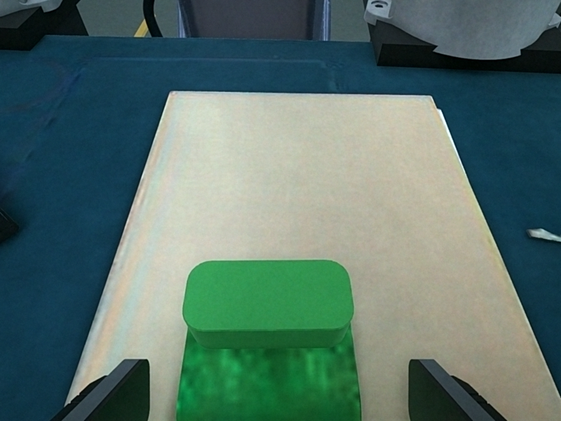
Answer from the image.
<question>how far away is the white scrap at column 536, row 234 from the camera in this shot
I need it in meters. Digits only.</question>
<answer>0.213</answer>
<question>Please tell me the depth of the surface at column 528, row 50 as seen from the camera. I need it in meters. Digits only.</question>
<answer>0.309</answer>
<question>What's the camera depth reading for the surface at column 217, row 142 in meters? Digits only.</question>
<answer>0.251</answer>
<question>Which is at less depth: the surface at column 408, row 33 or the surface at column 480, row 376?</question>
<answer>surface at column 480, row 376</answer>
